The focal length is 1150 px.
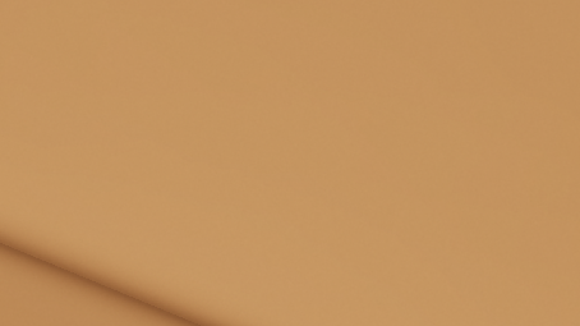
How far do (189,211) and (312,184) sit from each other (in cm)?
5.3

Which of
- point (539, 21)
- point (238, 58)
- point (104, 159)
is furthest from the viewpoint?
point (104, 159)

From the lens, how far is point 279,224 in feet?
1.41

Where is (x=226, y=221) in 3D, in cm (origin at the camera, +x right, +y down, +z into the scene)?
(-2.4, 2.2, 43.7)

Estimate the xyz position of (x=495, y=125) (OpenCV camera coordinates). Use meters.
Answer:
(0.069, -0.012, 0.386)

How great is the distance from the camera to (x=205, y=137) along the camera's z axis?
0.43 m

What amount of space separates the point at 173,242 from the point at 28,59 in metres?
0.09

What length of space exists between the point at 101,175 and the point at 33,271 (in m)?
0.05

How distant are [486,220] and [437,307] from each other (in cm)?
4.1

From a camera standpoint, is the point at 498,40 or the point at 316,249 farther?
the point at 316,249

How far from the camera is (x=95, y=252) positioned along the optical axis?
0.46 metres

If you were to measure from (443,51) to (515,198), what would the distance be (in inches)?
2.24

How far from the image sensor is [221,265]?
445 millimetres

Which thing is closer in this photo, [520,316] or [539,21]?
[539,21]

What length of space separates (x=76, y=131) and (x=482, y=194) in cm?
15.9

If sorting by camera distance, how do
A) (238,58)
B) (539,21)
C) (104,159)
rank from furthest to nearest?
(104,159), (238,58), (539,21)

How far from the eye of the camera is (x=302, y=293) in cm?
43.7

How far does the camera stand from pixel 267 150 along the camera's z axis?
0.42m

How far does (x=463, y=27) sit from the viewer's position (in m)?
0.38

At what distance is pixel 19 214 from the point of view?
0.47m

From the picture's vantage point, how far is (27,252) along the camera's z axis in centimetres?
47.6

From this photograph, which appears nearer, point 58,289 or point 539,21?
point 539,21

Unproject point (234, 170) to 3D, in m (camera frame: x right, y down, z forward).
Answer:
(-0.021, 0.003, 0.427)
